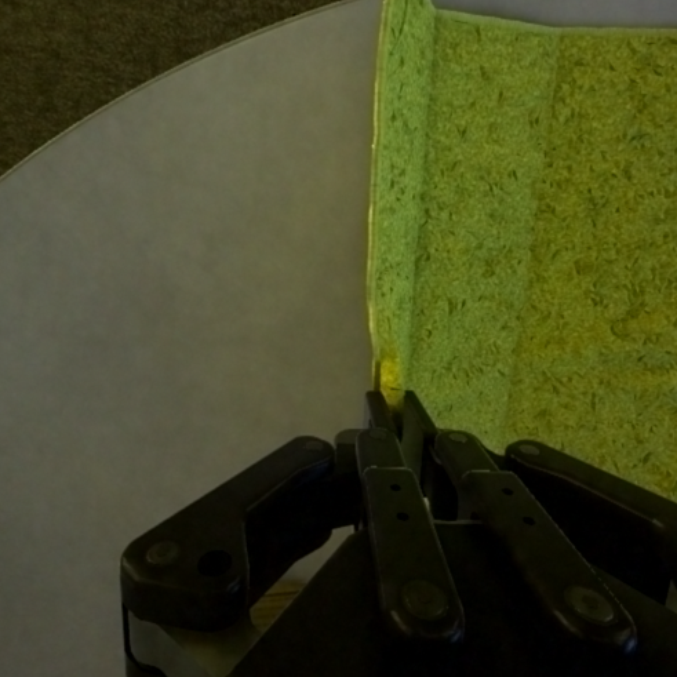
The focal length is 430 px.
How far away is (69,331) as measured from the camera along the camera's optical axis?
26.5cm

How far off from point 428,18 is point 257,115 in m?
0.102

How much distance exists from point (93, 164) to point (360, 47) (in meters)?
0.169

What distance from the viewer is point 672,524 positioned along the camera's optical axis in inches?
3.78

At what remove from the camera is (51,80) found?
0.827 metres

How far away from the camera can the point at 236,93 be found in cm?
23.1

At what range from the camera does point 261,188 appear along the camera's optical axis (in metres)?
0.247

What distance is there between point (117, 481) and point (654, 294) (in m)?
0.374

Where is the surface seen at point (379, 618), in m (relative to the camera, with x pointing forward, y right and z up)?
(0.072, 0.006, -0.044)

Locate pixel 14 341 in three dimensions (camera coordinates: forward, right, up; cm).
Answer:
(26.5, -20.9, -0.1)

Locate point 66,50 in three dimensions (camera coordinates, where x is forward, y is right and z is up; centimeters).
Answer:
(81.2, -56.7, 60.0)

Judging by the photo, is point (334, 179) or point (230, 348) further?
point (230, 348)

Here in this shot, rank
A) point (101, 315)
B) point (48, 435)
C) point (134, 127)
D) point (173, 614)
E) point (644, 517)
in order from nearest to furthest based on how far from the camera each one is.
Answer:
point (173, 614) < point (644, 517) < point (134, 127) < point (101, 315) < point (48, 435)

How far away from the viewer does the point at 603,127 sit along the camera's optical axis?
0.805 feet

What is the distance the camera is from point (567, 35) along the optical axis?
23.1cm

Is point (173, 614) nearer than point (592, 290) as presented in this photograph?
Yes

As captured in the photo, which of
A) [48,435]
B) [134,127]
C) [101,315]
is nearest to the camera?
[134,127]

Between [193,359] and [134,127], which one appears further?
[193,359]

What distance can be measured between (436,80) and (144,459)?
11.58 inches

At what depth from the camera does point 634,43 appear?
233mm

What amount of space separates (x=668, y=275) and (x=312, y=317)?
223 mm

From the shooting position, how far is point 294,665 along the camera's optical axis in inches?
2.54

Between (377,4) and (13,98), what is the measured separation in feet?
3.260
